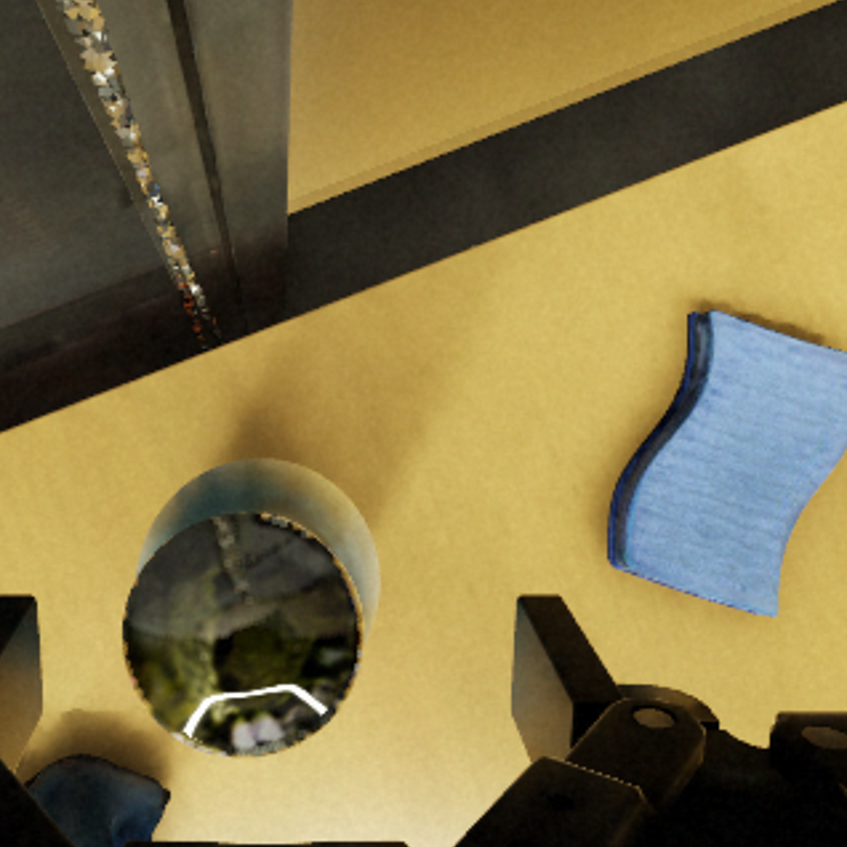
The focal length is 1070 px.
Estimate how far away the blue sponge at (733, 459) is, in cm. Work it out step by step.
Physical size ~ 11.0 cm
Opposite edges: (678, 590), (787, 335)
Size in the image = sqrt((787 - 678)**2 + (590 - 335)**2) = 277 px
Depth = focal length * physical size / size in the image = 1070 * 11.0 / 277 = 42.5 cm
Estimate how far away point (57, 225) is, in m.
0.381
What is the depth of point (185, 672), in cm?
16.6
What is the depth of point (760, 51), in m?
1.183
